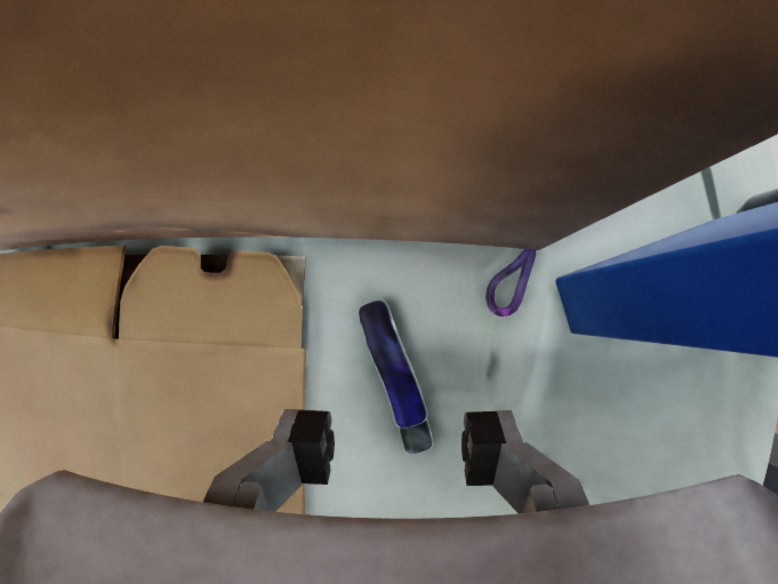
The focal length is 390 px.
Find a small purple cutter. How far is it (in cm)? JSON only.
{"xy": [411, 417], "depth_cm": 20.4}
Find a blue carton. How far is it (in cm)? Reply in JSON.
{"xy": [738, 274], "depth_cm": 8.0}
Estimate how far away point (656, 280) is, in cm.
12.0
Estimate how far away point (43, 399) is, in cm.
17.1
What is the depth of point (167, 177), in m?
0.10
